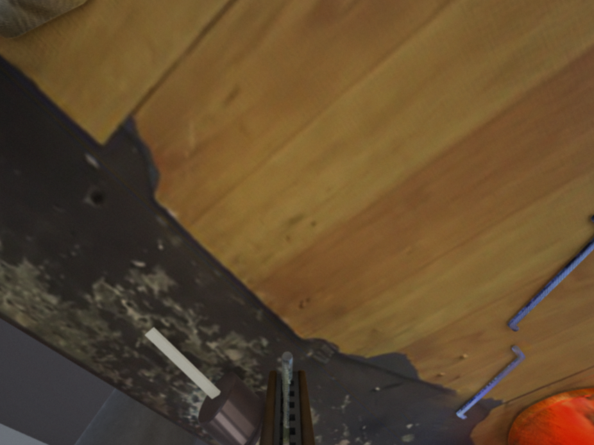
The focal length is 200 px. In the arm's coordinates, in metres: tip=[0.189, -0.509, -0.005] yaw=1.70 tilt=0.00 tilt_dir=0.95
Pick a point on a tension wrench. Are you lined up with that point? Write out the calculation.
Tension wrench: at (514, 363)
Going straight down, the gripper lands at: (287, 327)
Error right in the image ≈ 0.156 m
Error up in the image ≈ -0.030 m
Image right, in the arm's axes = (cos(yaw), sin(yaw)) = (cos(1.70), sin(1.70)) = (-0.129, 0.992)
Image up, in the arm's axes = (-sin(yaw), cos(yaw)) = (-0.992, -0.129)
Move = error right × image right + error up × image up = 0.156 × (-0.129, 0.992) + (-0.030) × (-0.992, -0.129) = (0.010, 0.159) m
Target = tip + move = (0.189, -0.509) + (0.010, 0.159) = (0.199, -0.350) m
Distance to move = √(0.010² + 0.159²) = 0.159 m
Lined up (within 0.02 m)? 0.159 ≥ 0.02, so no
